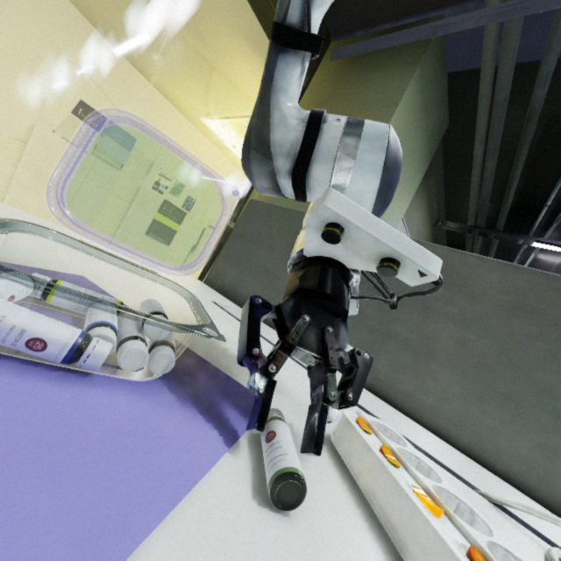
Input: I want to know how far the clear plastic container located at (110, 165) is from the white power strip located at (436, 529).
Output: Best guess: 42.9 cm.
Input: Estimate how far from the lens the power cord located at (543, 514) is.
Output: Looks like 29.8 cm.
Input: Need depth of pixel (291, 123) from the camera.
Output: The depth is 26.9 cm.
Input: I need to know: is the clear plastic container located at (110, 165) over 10 cm from the camera?
Output: Yes.
Input: Which is nearest the camera out of the green banded bottle located at (278, 431) and the white cylinder located at (9, 334)?
Output: Going with the white cylinder.
